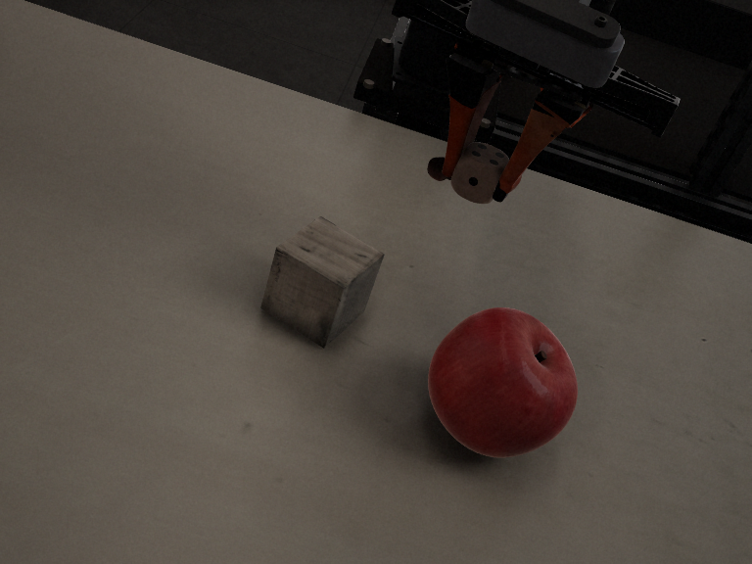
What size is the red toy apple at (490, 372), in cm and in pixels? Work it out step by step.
Physical span ≈ 7.8 cm
Endpoints: (449, 332), (555, 437)
Span in pixels = √((555 − 449)² + (437 − 332)²) = 149 px
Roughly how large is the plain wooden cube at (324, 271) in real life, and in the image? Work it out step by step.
Physical span ≈ 6.7 cm
Endpoints: (291, 328), (348, 232)
Span in pixels = √((348 − 291)² + (328 − 232)²) = 112 px
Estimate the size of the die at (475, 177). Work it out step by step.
Physical span ≈ 3.6 cm
Endpoints: (467, 199), (489, 144)
Span in pixels = √((489 − 467)² + (199 − 144)²) = 59 px
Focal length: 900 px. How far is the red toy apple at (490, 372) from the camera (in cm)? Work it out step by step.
Distance = focal length × physical span / span in pixels = 900 × 7.8 / 149 = 47.1 cm
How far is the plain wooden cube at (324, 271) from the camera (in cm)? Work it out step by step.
Distance = focal length × physical span / span in pixels = 900 × 6.7 / 112 = 53.8 cm
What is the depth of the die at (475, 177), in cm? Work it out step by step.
Distance = focal length × physical span / span in pixels = 900 × 3.6 / 59 = 54.9 cm
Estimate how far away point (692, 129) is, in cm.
98.8
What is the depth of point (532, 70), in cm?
49.8
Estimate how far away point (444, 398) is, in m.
0.476
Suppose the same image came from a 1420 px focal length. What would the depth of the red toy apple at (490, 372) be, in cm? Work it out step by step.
Distance = focal length × physical span / span in pixels = 1420 × 7.8 / 149 = 74.3 cm
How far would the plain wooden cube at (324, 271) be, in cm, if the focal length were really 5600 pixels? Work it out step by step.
Distance = focal length × physical span / span in pixels = 5600 × 6.7 / 112 = 335.0 cm
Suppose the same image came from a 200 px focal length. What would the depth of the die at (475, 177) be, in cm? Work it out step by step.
Distance = focal length × physical span / span in pixels = 200 × 3.6 / 59 = 12.2 cm
